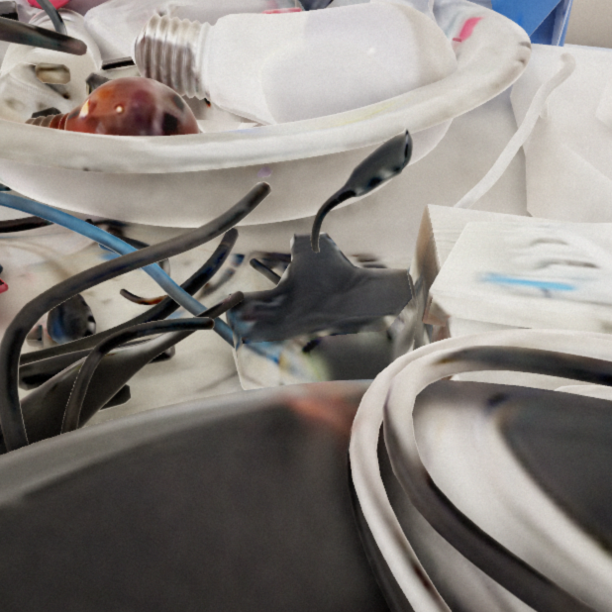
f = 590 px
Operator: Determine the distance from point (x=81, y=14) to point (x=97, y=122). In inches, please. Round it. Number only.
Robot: 7
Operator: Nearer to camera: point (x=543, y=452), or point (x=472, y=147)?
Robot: point (x=543, y=452)
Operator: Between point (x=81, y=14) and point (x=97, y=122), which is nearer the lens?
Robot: point (x=97, y=122)
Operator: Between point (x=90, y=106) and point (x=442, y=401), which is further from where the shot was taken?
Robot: point (x=90, y=106)
